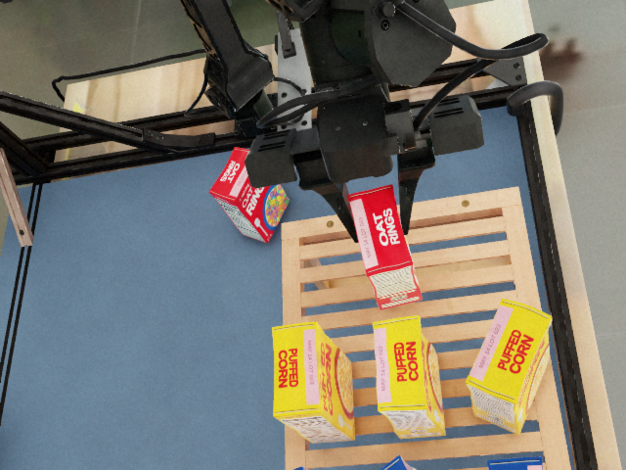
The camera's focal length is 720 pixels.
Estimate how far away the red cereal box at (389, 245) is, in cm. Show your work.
Physical size ~ 3.9 cm
Endpoints: (361, 253), (407, 241)
Size in pixels = sqrt((407 - 361)**2 + (253 - 241)**2) = 48 px
Depth = focal length * physical size / size in pixels = 720 * 3.9 / 48 = 58.5 cm
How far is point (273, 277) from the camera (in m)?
0.954
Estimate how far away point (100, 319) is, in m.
0.998
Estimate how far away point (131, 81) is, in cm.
117.8
